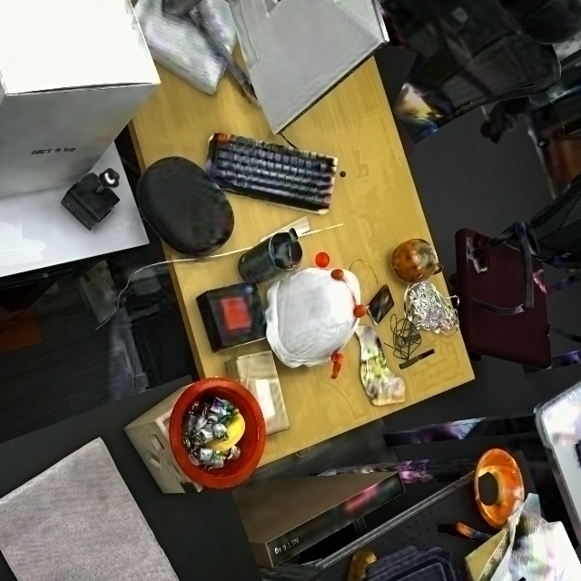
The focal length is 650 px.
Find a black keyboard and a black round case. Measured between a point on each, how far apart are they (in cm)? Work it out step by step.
Black keyboard: at (268, 176), depth ≈ 142.5 cm
Black round case: at (185, 209), depth ≈ 123.3 cm
Difference in the image plane ≈ 17.9 cm
Depth difference = 142.5 - 123.3 = 19.2 cm
Total distance = √(difference in the image plane² + depth difference²) = √(17.9² + 19.2²) = 26.2 cm
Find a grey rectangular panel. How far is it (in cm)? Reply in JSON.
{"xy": [289, 36], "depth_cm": 122.3}
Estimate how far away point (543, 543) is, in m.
1.422
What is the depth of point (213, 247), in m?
1.262
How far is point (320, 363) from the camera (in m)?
1.334
